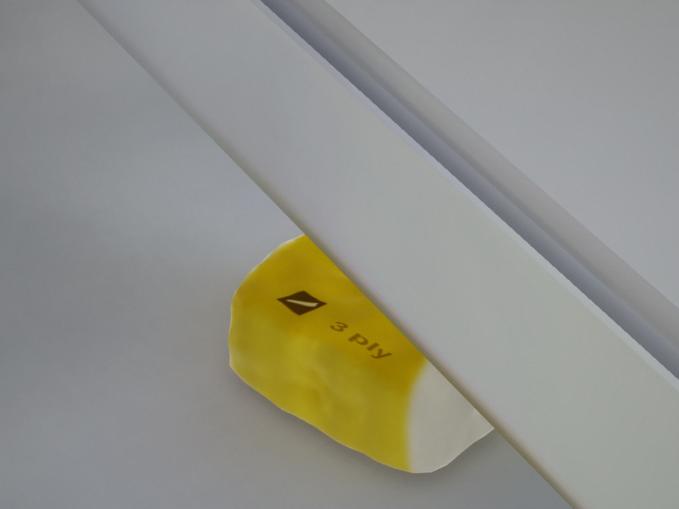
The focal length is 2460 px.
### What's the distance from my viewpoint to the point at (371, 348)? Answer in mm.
That's 964 mm.

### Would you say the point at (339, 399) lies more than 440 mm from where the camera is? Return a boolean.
True

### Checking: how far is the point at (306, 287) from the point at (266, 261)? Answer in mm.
That's roughly 28 mm.

